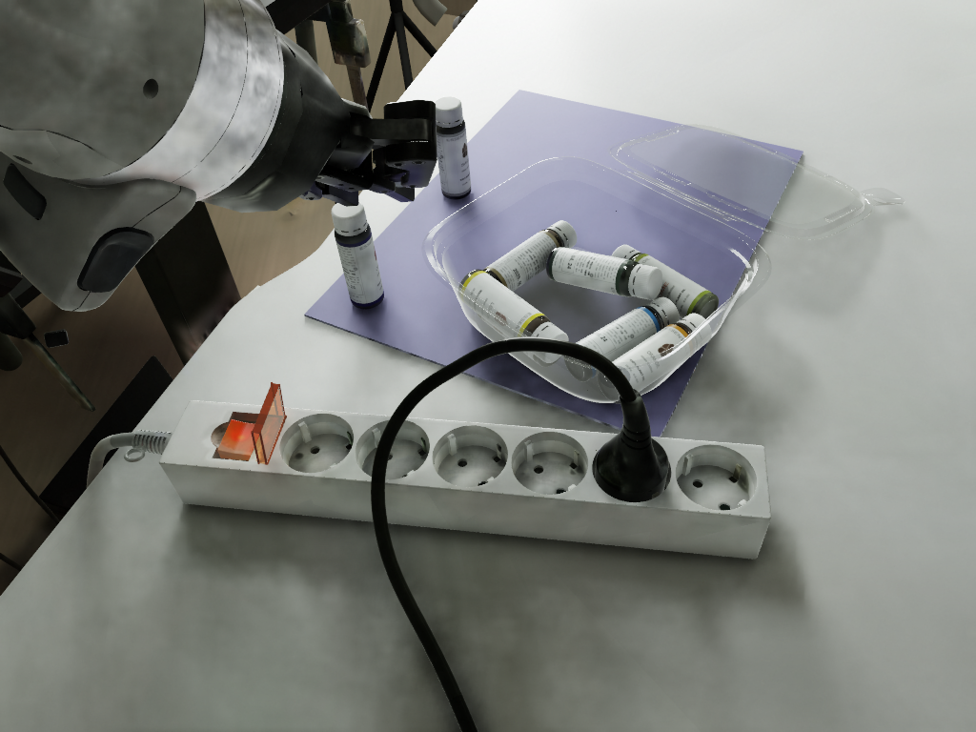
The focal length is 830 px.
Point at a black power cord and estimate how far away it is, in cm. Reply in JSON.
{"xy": [571, 350], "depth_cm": 38.5}
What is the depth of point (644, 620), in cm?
41.0
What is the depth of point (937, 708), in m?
0.37
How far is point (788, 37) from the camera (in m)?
0.80
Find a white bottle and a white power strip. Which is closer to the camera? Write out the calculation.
White bottle: at (358, 256), depth ≈ 53.5 cm
White power strip: at (430, 482), depth ≈ 42.5 cm
Depths: 42.5 < 53.5
Closer to the camera: white power strip
